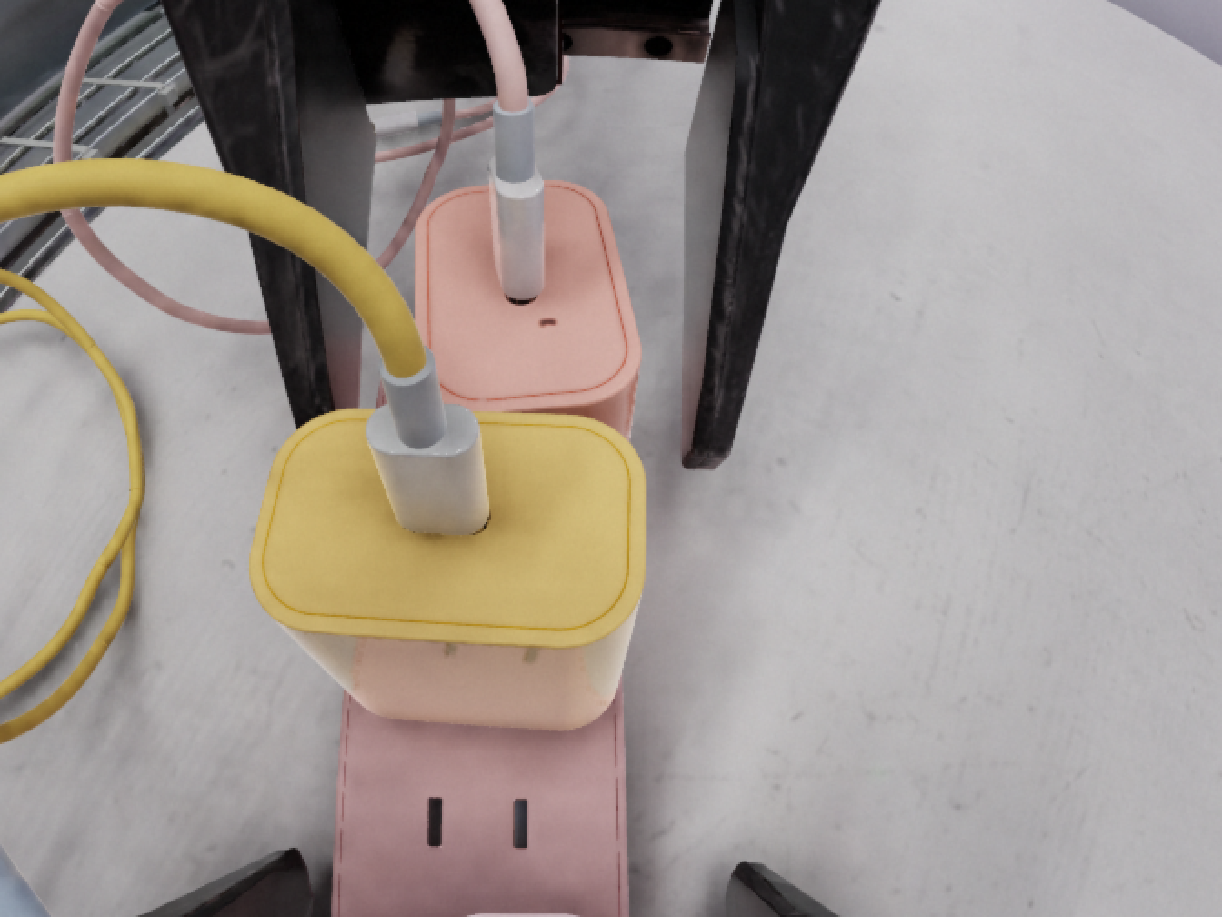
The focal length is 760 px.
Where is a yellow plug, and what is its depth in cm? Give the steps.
Location: (402, 619)
Edges: (249, 560), (645, 575)
Size in the image = sqrt((645 - 249)^2 + (575 - 560)^2) = 396 px
Actual size ≈ 4.3 cm
Depth = focal length * actual size / size in the image = 760 * 4.3 / 396 = 8.3 cm
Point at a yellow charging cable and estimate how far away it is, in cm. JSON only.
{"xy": [180, 195], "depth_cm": 4.1}
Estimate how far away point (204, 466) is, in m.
0.165
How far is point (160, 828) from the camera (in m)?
0.130
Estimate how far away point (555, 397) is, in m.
0.087
